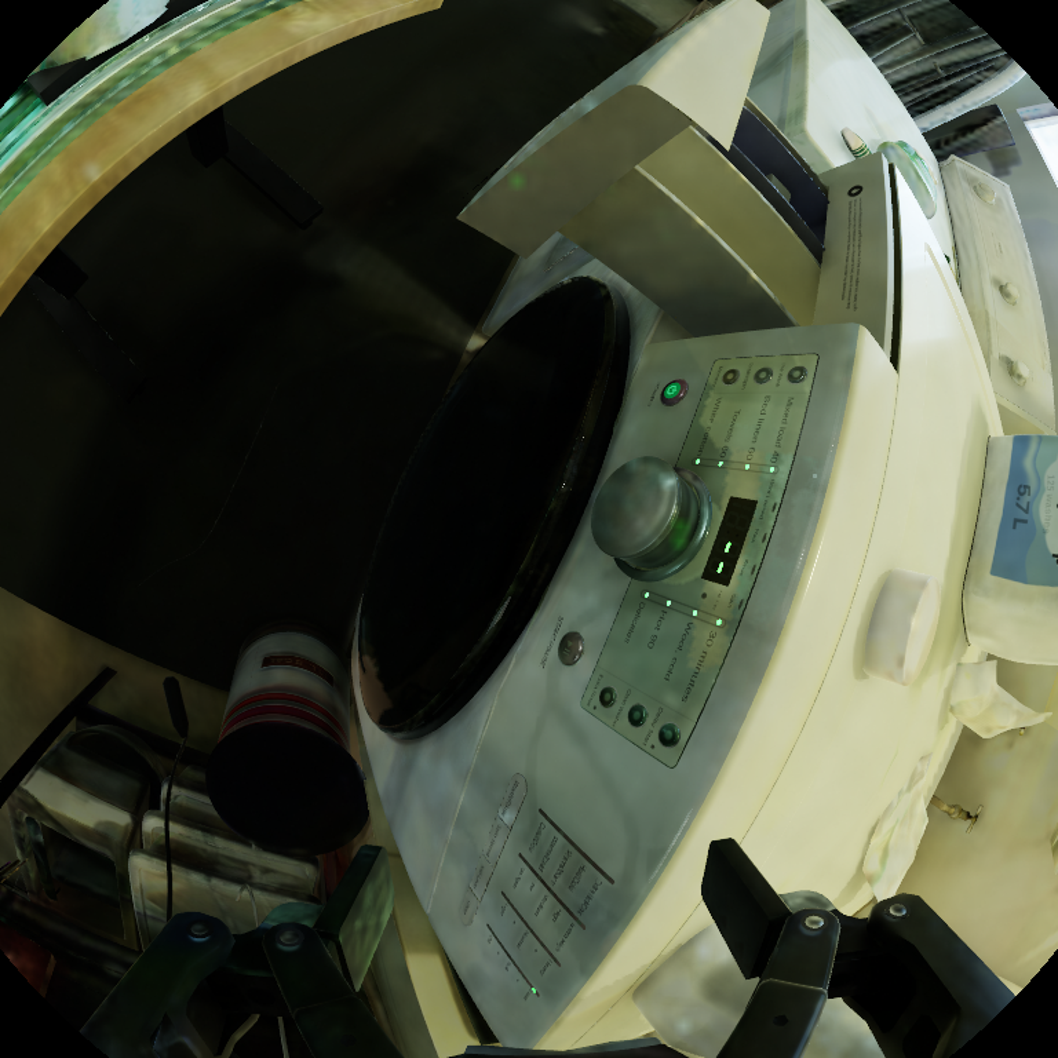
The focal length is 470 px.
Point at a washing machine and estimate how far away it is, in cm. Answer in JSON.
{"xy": [546, 431], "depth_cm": 30.1}
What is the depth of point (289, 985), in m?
0.04
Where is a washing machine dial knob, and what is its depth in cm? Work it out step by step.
Location: (638, 500)
Edges: (606, 553), (681, 478)
Span in the image = sqrt((681 - 606)**2 + (553 - 478)**2) = 106 px
Physical span ~ 4.8 cm
Depth = focal length * physical span / span in the image = 470 * 4.8 / 106 = 21.3 cm
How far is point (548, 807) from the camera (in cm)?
21.0
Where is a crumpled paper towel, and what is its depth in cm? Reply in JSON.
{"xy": [901, 846], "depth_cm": 31.2}
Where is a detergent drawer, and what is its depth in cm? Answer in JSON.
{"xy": [657, 135], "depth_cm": 12.6}
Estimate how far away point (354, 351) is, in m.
0.97
